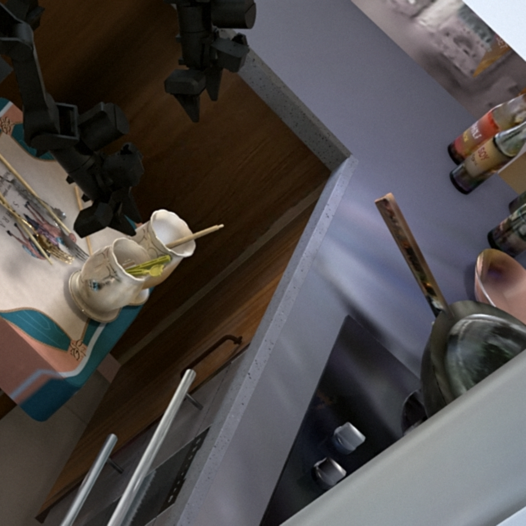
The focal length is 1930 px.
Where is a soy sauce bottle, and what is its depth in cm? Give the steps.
Position in the image: (491, 163)
Endpoints: (483, 145), (501, 168)
Apparent size = sqrt((501 - 483)**2 + (168 - 145)**2) = 29 px
Real size ~ 5.5 cm
Distance from the camera = focal length * real size / apparent size = 1930 * 5.5 / 29 = 366.0 cm
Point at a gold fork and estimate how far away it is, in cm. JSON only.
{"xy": [46, 245], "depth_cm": 327.0}
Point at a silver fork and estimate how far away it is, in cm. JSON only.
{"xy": [69, 241], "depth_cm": 331.8}
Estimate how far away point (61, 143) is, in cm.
301.5
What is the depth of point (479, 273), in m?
3.484
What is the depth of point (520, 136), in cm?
356.4
